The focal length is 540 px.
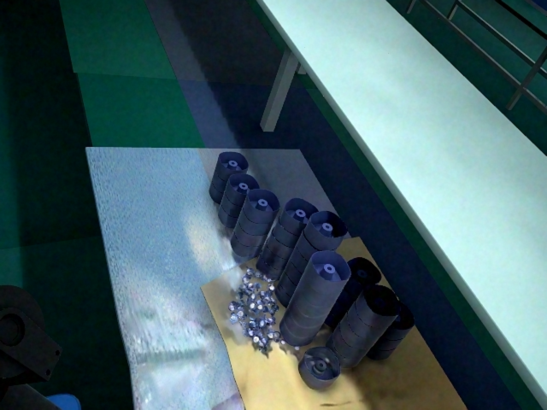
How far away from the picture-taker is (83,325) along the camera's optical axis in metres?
1.949

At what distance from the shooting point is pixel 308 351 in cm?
119.8

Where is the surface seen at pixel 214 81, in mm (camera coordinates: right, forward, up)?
(-222, 2016, 462)

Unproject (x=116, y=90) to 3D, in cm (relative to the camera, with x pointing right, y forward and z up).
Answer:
(-52.0, 178.7, 37.8)

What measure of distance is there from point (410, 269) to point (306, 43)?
0.720m

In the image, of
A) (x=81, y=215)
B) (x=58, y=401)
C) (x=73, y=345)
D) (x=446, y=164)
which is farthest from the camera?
(x=81, y=215)

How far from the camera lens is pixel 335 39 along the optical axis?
52.64 inches

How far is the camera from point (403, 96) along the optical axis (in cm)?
121.4

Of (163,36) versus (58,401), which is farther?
(163,36)

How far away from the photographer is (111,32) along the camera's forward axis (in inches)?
80.87

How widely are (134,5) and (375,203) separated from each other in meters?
1.350

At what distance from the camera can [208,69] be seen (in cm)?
207.0

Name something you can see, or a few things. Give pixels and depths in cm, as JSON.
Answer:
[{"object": "dark round container", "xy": [328, 227], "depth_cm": 119.4}]

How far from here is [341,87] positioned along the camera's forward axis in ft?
3.793

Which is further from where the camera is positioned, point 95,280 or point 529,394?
point 95,280

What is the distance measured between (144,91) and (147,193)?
1.685ft

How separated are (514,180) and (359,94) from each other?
14.29 inches

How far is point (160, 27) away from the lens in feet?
7.220
